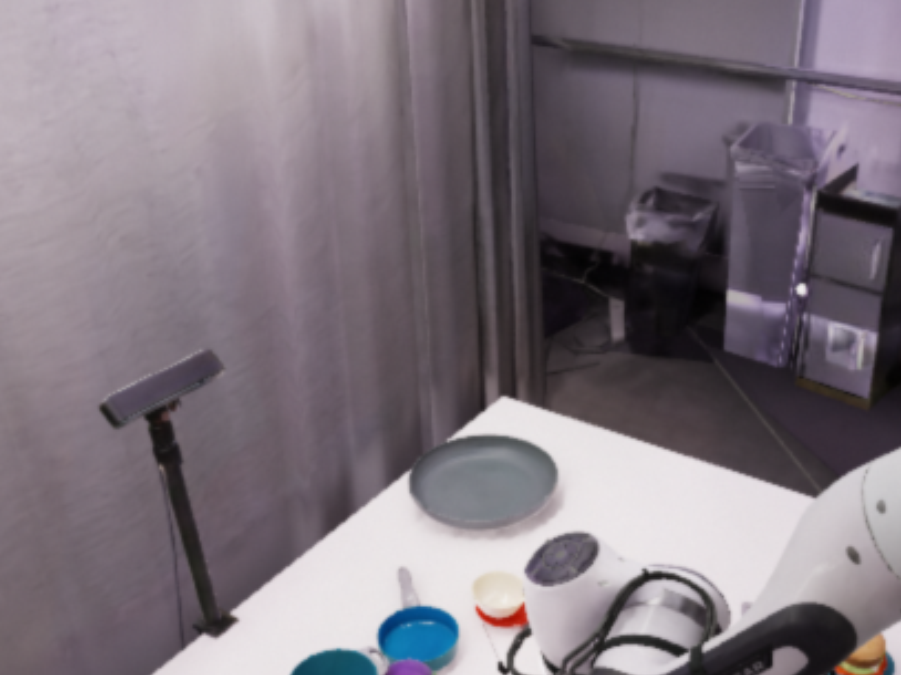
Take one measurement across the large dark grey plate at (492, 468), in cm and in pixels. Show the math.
Real size ≈ 25.0 cm
Edges: (407, 482), (557, 482)
Size in pixels = 557 − 407 = 150 px
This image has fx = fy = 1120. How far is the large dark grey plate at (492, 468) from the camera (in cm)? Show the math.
Depth = focal length × real size / size in pixels = 1120 × 25.0 / 150 = 186.7 cm
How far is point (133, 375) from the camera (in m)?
1.933
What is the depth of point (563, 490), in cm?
188.4
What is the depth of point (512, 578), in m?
1.643
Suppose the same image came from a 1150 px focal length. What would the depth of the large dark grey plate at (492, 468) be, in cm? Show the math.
Depth = focal length × real size / size in pixels = 1150 × 25.0 / 150 = 191.7 cm
